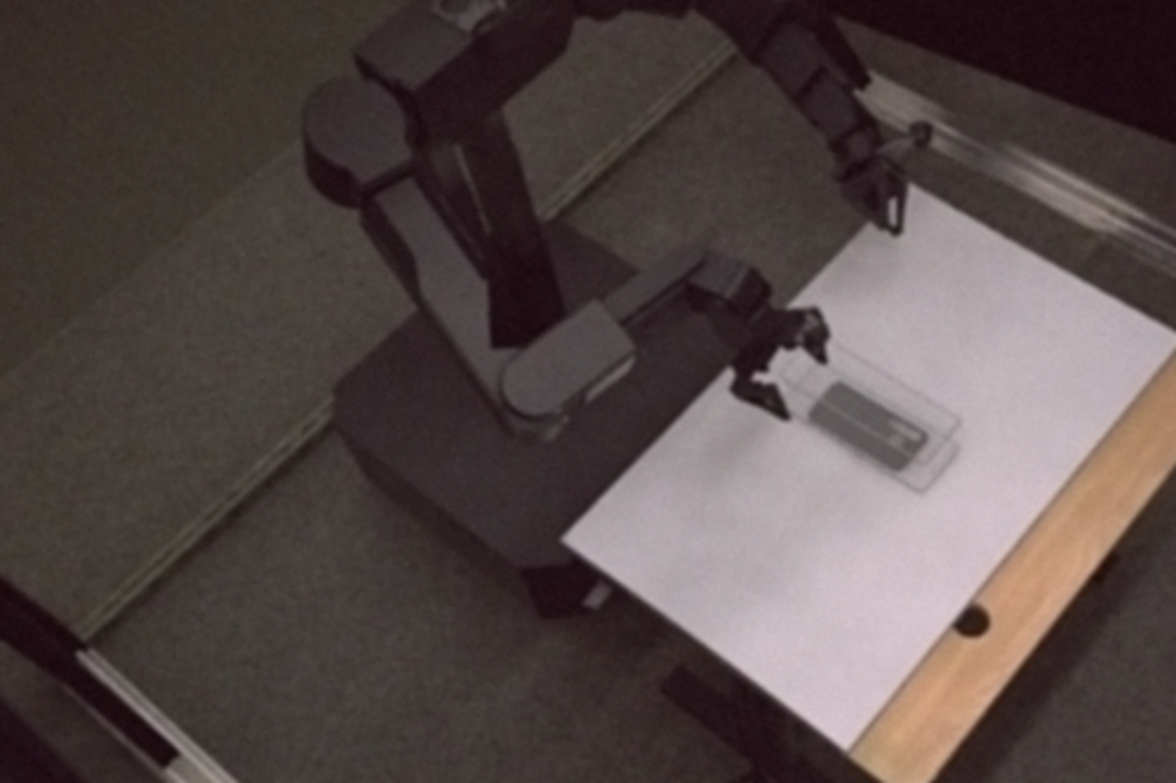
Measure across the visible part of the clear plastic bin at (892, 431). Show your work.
Real size ≈ 11.7 cm
Edges: (846, 448), (891, 376)
Apparent size = √((891 - 846)² + (448 - 376)²) = 85 px
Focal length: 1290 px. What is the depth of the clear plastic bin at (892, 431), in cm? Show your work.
Distance from the camera = focal length × real size / apparent size = 1290 × 11.7 / 85 = 177.6 cm
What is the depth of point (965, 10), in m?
2.828
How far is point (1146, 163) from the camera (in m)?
2.827
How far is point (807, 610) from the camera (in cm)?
171.2
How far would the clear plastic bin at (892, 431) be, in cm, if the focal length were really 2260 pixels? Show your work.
Distance from the camera = focal length × real size / apparent size = 2260 × 11.7 / 85 = 311.1 cm
